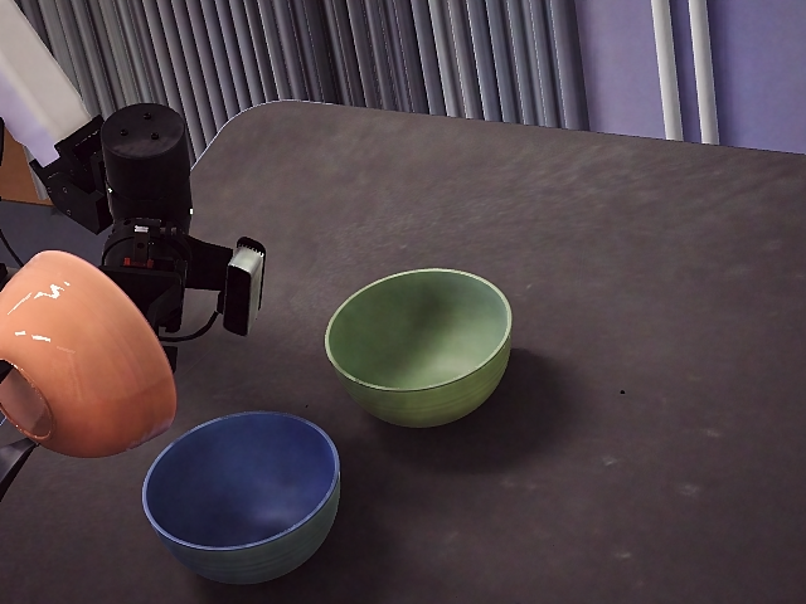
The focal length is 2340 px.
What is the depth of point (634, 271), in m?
1.95
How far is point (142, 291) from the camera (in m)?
1.66
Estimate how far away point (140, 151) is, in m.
1.69
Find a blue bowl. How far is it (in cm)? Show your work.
Position in the image: (258, 529)
Edge pixels: (142, 497), (339, 497)
Size in pixels = 339 − 142 = 197 px
Real size ≈ 14.7 cm
Distance = focal length × real size ÷ size in pixels = 2340 × 14.7 ÷ 197 = 174.6 cm
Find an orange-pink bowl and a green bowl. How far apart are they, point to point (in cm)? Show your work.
Orange-pink bowl: pixel (78, 386), depth ≈ 150.4 cm
Green bowl: pixel (441, 370), depth ≈ 188.2 cm
Difference across the image ≈ 23.9 cm
Depth difference = 188.2 − 150.4 = 37.8 cm
Straight-line distance = √(difference across the image² + depth difference²) = √(23.9² + 37.8²) = 44.7 cm
